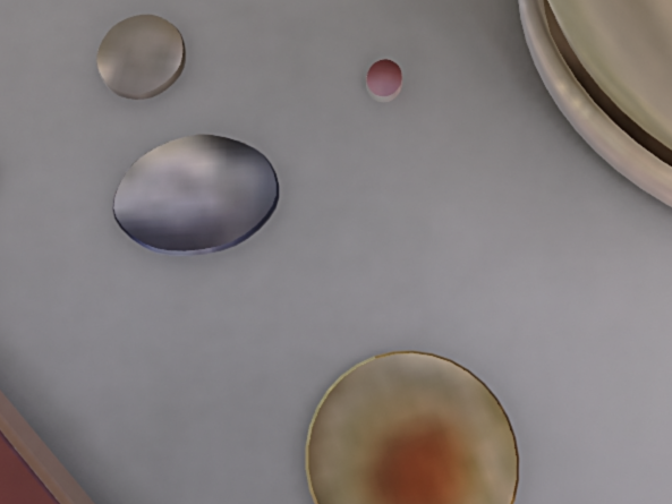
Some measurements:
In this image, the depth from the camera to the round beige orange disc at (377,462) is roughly 14.9 cm.
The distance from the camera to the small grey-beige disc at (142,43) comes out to 19.1 cm.
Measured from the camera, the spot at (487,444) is 14.9 cm away.
